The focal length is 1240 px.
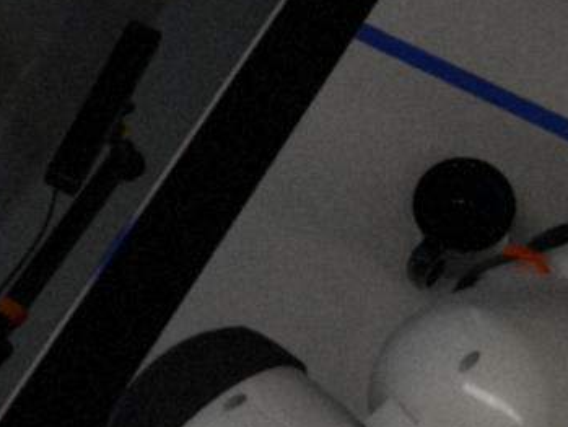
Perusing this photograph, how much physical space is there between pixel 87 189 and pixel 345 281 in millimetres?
286

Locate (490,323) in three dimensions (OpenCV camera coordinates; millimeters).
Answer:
(91, 49, 544)

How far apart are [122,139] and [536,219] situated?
443mm

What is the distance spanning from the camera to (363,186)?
134.8 cm

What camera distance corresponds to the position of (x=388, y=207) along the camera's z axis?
1.335 meters

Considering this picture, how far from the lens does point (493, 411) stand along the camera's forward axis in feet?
1.734

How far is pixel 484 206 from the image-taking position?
1306 millimetres

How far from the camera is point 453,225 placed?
1304 millimetres

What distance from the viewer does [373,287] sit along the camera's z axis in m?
1.302

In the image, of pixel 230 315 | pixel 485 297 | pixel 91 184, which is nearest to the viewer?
pixel 485 297

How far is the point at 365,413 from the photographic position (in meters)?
1.252

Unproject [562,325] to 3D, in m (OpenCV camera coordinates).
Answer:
(0.128, 0.052, 0.568)

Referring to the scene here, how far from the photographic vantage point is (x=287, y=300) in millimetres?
1307

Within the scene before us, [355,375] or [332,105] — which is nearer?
[355,375]

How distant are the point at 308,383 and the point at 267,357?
0.022 metres

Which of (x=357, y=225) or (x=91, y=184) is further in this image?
(x=357, y=225)

